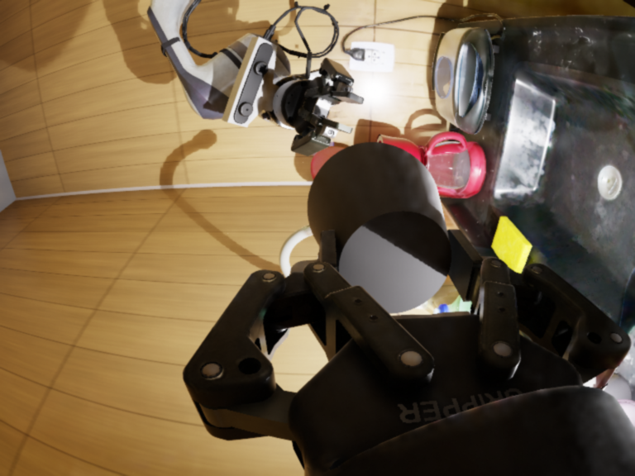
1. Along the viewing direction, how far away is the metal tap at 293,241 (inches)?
17.5 inches
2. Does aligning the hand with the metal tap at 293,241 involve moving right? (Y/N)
N
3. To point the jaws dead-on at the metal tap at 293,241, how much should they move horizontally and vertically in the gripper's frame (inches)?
left 3.1 inches and down 4.6 inches
